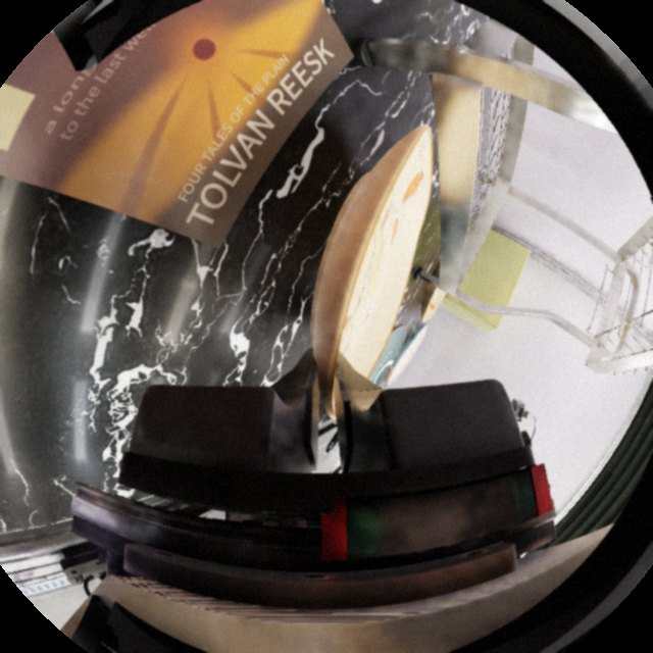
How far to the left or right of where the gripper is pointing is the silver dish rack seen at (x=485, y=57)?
Something like 83 millimetres right.
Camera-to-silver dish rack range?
76 millimetres from the camera.
